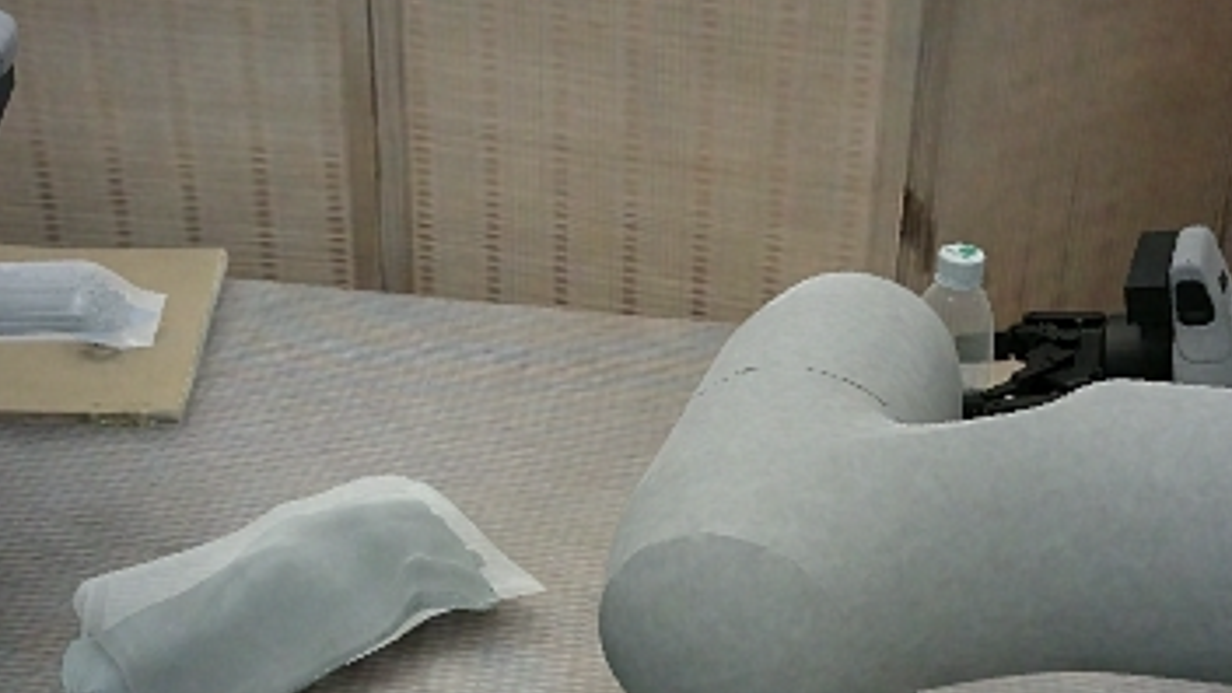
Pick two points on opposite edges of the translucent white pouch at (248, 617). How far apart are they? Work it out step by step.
Real size ≈ 23.6 cm
Edges: (126, 676), (465, 515)
Apparent size = √((465 − 126)² + (676 − 515)²) = 375 px
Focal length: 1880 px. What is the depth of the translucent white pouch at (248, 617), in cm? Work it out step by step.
Depth = focal length × real size / apparent size = 1880 × 23.6 / 375 = 118.3 cm
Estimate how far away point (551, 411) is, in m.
1.49
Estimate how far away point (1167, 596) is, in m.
0.66
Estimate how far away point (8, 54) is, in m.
1.07
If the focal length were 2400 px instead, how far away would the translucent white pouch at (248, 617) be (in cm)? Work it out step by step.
Depth = focal length × real size / apparent size = 2400 × 23.6 / 375 = 151.0 cm
